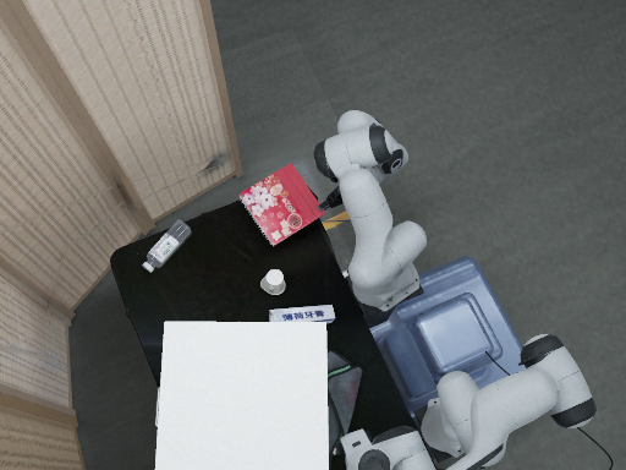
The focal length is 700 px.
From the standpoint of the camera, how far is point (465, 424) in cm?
183.1

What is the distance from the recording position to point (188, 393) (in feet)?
5.456

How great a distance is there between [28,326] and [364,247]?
4.254 ft

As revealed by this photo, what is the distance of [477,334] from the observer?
7.492 feet

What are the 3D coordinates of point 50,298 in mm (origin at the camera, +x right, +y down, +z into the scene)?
(-1019, 245, 2729)

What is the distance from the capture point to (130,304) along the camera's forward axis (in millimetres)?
2302

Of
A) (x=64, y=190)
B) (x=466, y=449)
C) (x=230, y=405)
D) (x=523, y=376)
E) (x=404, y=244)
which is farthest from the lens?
(x=64, y=190)

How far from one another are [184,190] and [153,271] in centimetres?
77.4

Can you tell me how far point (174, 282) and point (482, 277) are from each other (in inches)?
47.40

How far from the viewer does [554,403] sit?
153.4cm

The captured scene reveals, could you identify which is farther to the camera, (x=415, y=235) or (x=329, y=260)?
(x=329, y=260)

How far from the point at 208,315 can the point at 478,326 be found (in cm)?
88.4

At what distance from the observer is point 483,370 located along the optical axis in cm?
261.9

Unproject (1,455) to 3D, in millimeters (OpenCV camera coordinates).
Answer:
(-877, 622, 1979)

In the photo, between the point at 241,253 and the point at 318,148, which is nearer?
the point at 318,148

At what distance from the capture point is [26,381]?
93.24 inches

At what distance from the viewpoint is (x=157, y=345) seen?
226.0 cm
